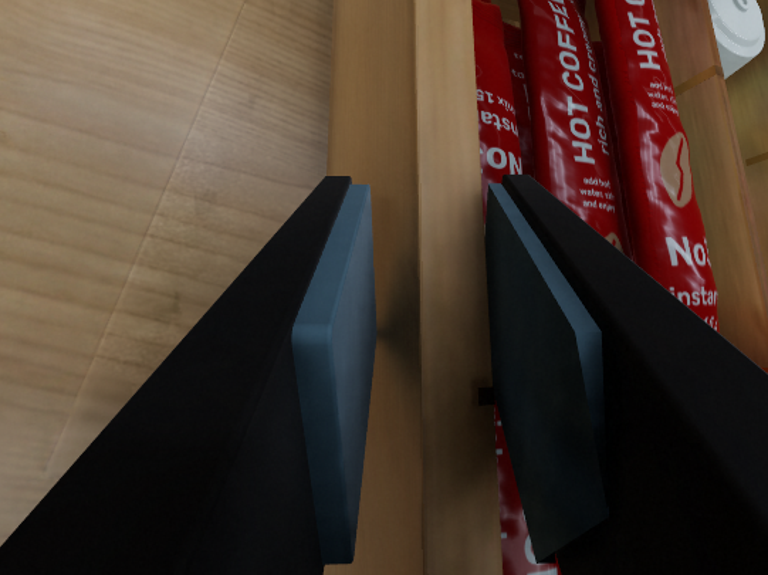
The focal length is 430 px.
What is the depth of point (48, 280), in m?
0.109
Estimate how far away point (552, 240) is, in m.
0.045
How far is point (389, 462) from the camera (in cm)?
6.7
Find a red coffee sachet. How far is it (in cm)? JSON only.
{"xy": [652, 134], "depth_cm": 9.5}
